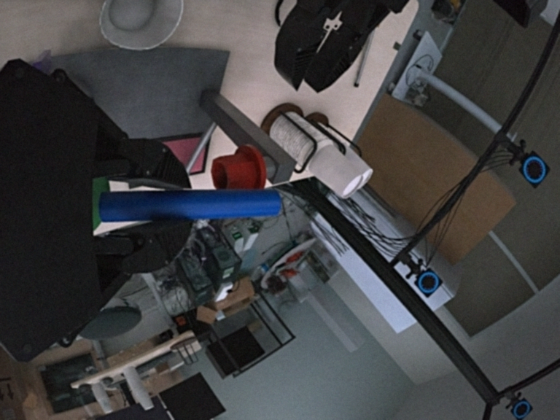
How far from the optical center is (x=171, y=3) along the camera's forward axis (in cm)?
16.1

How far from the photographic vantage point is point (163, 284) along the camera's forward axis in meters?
1.714

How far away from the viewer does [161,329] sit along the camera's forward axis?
1.377 metres

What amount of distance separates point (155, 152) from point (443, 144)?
1.991m

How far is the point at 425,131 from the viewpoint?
5.347 feet

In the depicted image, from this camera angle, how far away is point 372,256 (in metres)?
1.338

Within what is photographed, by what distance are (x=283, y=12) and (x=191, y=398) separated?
1.745 m

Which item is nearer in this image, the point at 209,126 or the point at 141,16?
the point at 141,16

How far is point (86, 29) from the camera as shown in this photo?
15.9 cm

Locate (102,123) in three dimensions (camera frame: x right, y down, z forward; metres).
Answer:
(-0.077, -0.038, 0.083)

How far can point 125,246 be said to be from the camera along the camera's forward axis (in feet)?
0.323

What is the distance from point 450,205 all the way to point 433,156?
32.28 inches

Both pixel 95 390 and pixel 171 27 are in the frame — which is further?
pixel 95 390

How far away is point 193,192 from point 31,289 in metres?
0.136

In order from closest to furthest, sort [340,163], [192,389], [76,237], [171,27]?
[76,237] → [171,27] → [340,163] → [192,389]

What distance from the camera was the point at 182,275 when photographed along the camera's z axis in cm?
161.7

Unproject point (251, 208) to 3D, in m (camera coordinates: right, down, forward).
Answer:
(-0.022, -0.001, 0.187)
